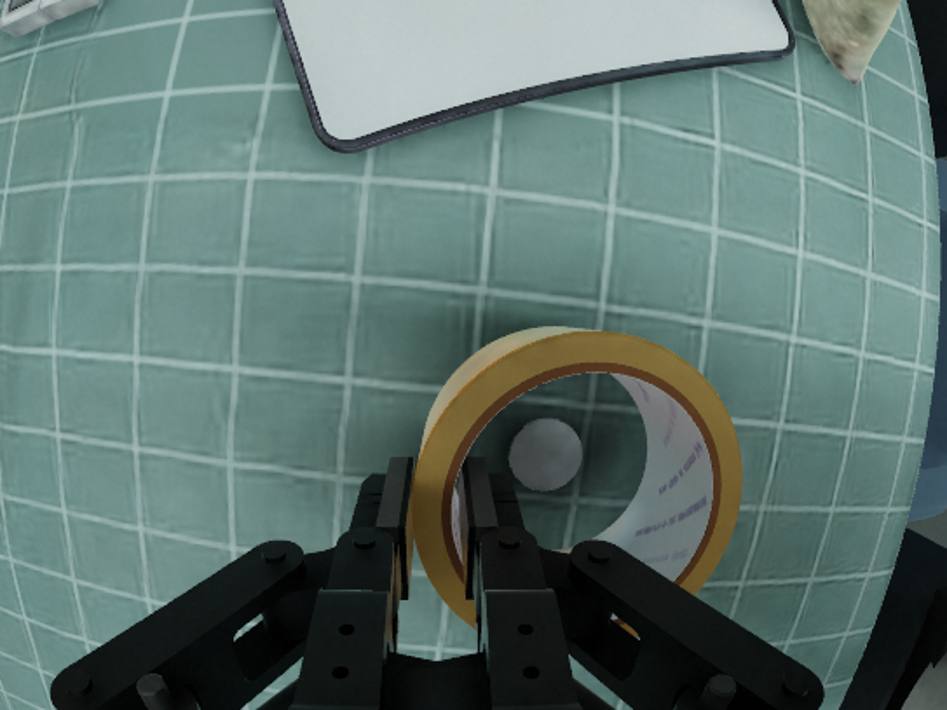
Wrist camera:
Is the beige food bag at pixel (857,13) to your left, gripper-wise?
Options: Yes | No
No
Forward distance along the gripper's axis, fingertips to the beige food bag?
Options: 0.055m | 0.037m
0.055m
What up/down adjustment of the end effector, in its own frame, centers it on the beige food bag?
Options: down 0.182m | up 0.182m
up 0.182m
